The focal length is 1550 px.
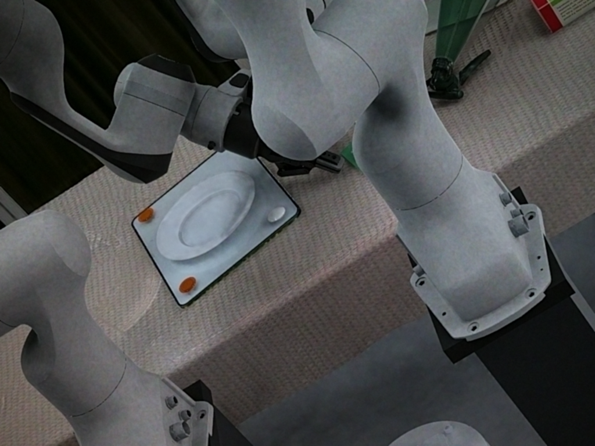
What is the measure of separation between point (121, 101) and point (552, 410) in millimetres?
734

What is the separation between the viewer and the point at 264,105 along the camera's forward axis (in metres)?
1.720

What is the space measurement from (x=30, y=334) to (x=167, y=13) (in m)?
0.997

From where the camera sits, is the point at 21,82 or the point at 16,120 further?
the point at 16,120

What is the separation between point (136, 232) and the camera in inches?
97.44

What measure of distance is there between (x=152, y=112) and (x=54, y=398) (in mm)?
454

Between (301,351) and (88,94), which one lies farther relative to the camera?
(88,94)

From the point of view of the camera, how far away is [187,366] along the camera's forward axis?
2.183 meters

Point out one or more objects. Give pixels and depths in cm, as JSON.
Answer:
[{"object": "white plate", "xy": [228, 191], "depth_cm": 240.1}]

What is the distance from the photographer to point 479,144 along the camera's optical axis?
214.0 centimetres

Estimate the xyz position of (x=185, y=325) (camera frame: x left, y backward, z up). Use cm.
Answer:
(16.1, -223.7, -14.8)

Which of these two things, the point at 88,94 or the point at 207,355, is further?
the point at 88,94

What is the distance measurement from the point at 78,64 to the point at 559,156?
1.050 meters

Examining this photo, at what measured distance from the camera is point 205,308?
223.8cm

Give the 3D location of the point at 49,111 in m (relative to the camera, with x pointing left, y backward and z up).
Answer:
(0.335, -2.090, 0.151)

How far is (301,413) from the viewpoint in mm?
3110

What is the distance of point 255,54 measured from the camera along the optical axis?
1.725 metres

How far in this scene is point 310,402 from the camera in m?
3.118
